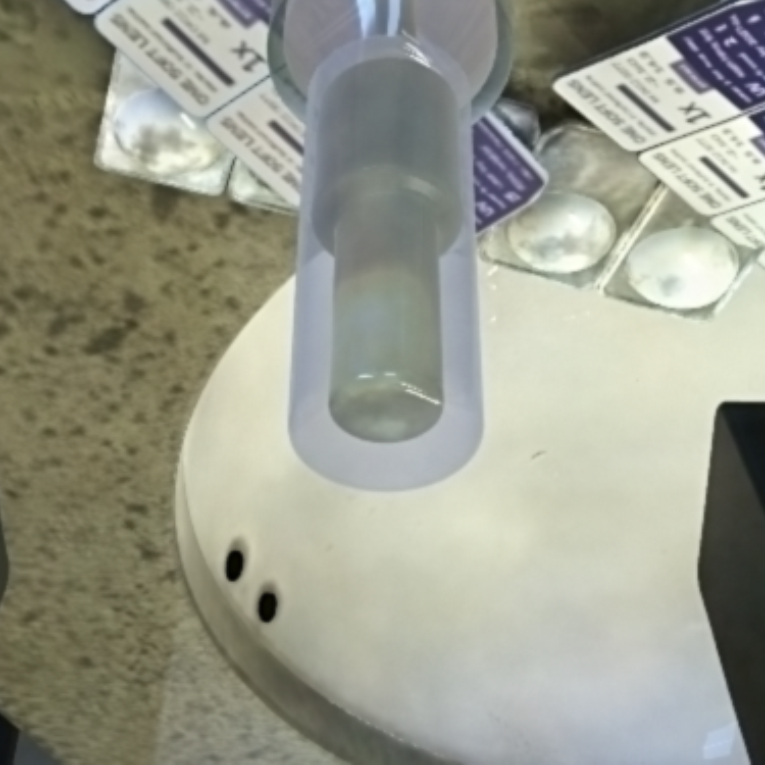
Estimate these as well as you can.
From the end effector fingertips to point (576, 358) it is 41.9 centimetres.
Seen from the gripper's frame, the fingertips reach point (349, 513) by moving 1.9 centimetres to the left, 26.1 centimetres down and 31.7 centimetres forward.
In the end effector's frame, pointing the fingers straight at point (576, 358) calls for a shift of 7.6 centimetres to the right and 20.9 centimetres down.
